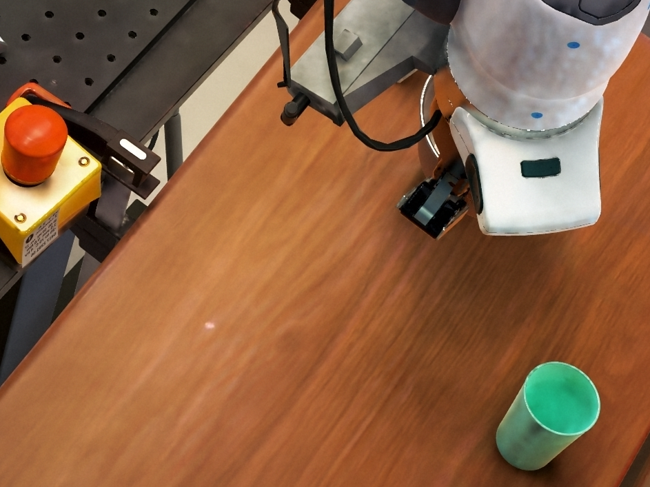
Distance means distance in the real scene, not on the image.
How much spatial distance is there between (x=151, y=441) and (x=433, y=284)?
0.737ft

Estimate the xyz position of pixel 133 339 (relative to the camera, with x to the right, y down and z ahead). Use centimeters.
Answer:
(-11.7, 5.9, 121.3)

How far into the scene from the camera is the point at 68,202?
3.949 feet

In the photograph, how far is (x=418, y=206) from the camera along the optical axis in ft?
3.789

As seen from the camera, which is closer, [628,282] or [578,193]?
[578,193]

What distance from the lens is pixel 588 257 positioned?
1334 millimetres

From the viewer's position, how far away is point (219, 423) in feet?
3.937

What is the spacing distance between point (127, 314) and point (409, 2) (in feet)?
1.048

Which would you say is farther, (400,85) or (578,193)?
(400,85)

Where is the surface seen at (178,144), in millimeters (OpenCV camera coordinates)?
(-149, -100, 2019)

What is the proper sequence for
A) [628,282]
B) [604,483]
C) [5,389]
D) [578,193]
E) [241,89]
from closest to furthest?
[578,193]
[5,389]
[604,483]
[628,282]
[241,89]

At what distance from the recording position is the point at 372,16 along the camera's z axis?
3.574 ft

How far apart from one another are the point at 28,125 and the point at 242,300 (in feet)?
0.603

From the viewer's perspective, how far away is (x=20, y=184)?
3.893 feet

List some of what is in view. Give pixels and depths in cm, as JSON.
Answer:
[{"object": "teal cup", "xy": [550, 405], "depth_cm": 124.0}, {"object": "yellow emergency stop box", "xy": [41, 163], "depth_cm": 116.1}]

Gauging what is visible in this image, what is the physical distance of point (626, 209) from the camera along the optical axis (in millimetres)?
1363

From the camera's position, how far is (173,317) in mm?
1228

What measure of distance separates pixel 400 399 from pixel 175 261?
166 millimetres
